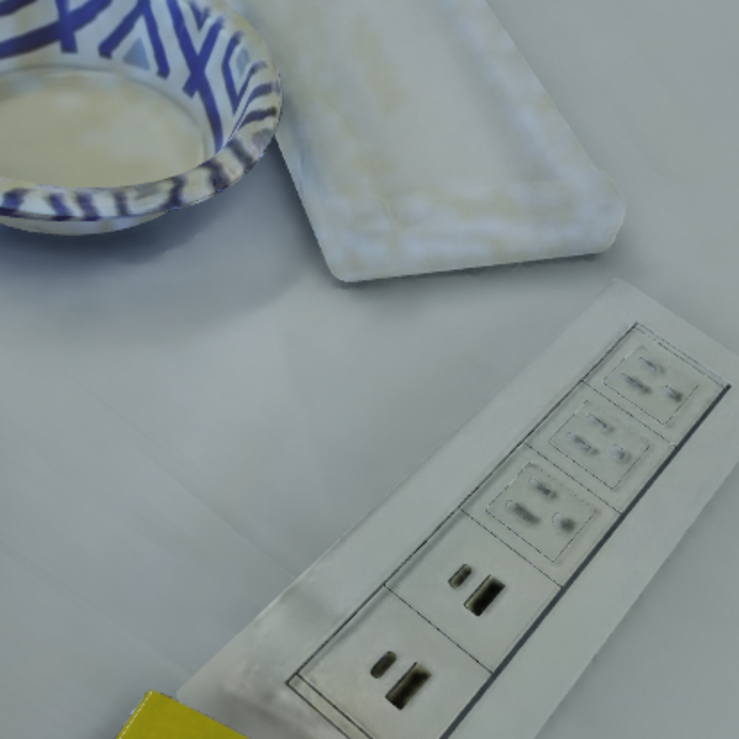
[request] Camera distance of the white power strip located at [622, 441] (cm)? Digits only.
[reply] 34.1
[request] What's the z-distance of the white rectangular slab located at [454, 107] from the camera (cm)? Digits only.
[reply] 42.3
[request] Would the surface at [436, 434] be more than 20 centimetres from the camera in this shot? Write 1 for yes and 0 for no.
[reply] 1
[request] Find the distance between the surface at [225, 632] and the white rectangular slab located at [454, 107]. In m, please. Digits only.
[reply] 0.245
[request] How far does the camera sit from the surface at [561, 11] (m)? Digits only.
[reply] 0.527
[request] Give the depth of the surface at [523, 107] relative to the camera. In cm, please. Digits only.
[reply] 42.3
